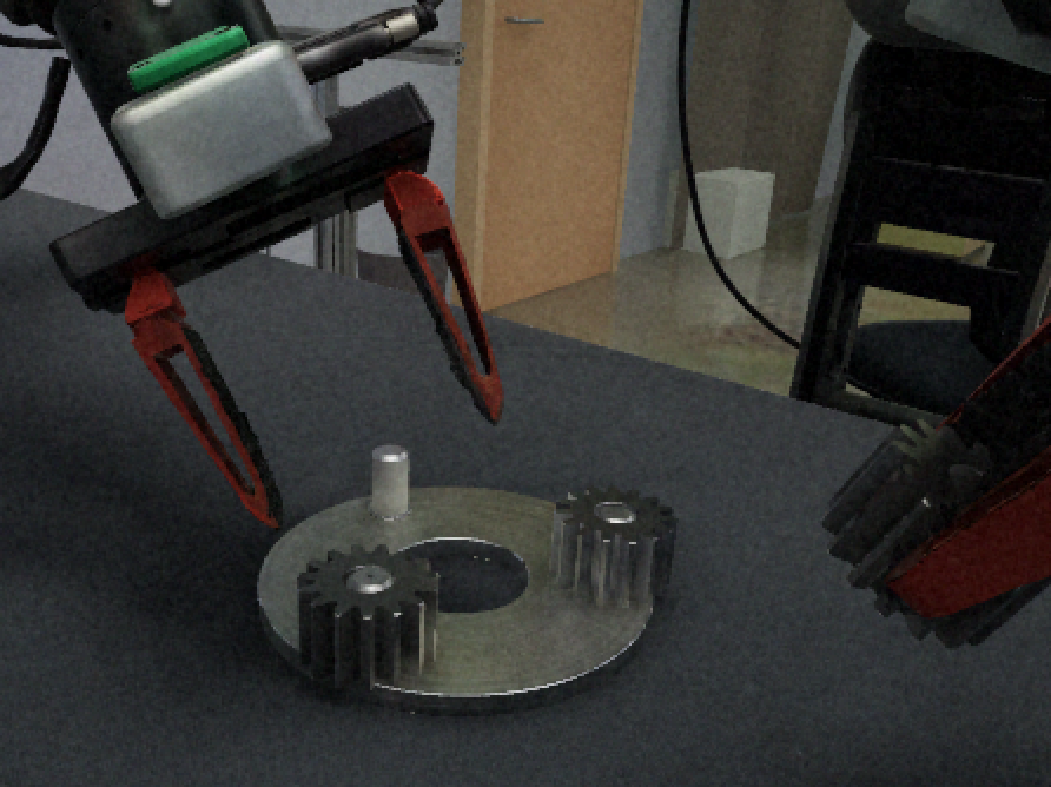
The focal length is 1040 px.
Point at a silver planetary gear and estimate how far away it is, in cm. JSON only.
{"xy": [340, 613], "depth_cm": 29.4}
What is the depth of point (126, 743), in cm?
28.9
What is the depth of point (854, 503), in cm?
22.1
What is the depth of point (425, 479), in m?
0.453
